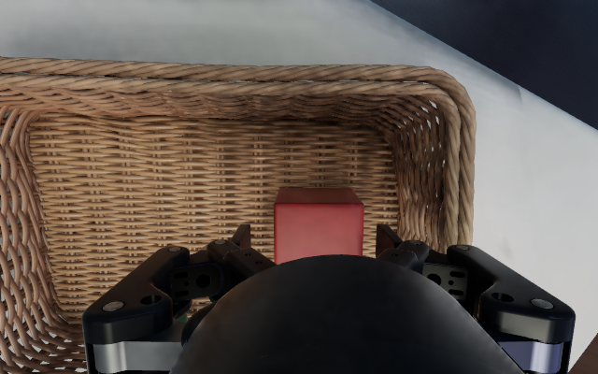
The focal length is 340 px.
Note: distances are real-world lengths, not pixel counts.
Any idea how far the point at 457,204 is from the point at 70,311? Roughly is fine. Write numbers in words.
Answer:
eleven inches
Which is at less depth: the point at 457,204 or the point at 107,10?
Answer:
the point at 457,204
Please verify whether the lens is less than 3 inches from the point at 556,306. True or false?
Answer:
false
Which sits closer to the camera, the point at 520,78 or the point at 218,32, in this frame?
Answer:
the point at 218,32
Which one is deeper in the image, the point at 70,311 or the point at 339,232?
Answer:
the point at 70,311
